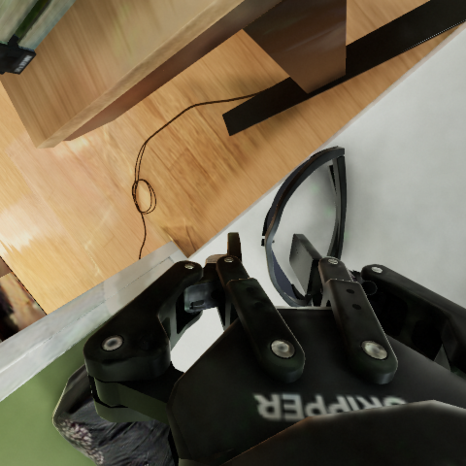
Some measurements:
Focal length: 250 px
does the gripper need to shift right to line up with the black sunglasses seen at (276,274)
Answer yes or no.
Yes.
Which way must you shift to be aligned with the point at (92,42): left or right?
left
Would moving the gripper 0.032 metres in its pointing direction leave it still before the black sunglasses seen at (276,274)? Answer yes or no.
Yes.
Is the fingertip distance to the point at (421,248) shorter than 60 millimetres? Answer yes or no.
No.
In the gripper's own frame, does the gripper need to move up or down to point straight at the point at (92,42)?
up
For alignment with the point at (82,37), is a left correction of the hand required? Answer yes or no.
Yes.
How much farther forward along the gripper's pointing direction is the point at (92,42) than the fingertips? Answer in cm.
12.6
